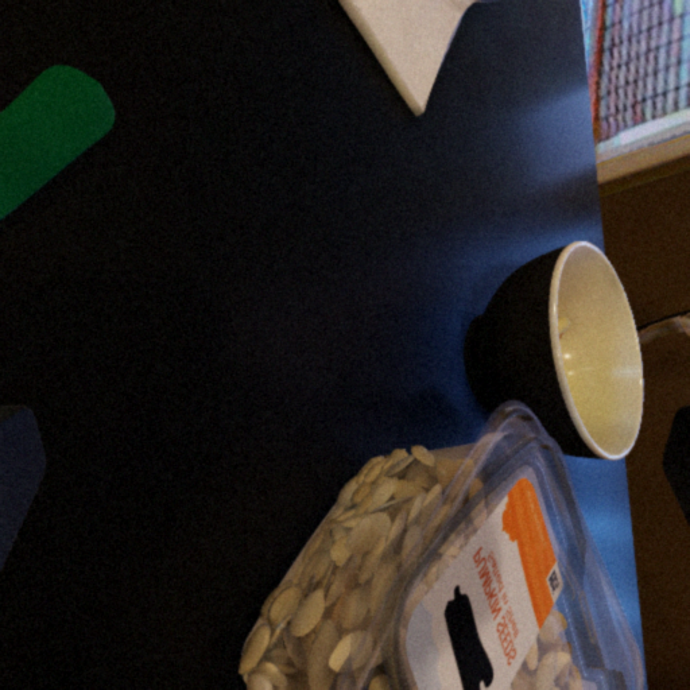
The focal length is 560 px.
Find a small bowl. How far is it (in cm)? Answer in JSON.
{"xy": [600, 406], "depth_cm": 32.1}
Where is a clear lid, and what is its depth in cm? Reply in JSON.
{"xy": [495, 543], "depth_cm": 18.6}
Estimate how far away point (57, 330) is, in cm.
15.9
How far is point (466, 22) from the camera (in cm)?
37.1
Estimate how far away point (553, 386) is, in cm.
24.8
